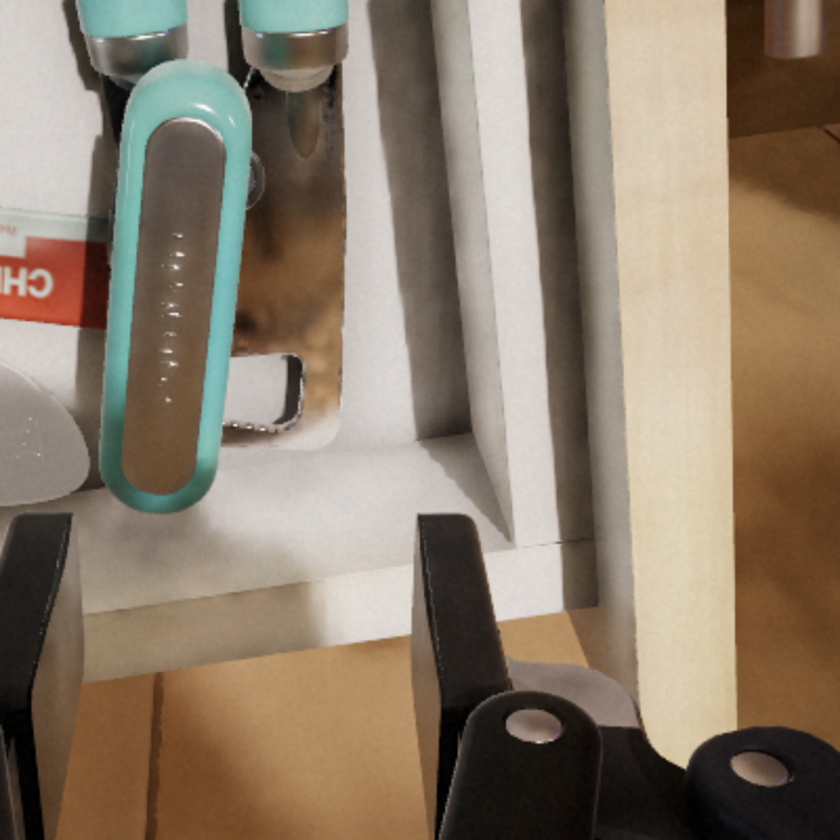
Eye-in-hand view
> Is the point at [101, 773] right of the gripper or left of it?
left
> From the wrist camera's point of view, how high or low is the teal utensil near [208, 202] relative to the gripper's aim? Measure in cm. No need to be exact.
up: 1 centimeter
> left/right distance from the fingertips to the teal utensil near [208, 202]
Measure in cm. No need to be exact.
left: 1 centimeter
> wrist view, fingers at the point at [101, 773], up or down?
down
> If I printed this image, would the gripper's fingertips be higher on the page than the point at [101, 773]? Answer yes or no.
yes
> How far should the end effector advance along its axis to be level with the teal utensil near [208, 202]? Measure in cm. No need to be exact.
roughly 11 centimeters
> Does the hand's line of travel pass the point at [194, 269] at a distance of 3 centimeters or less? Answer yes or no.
yes
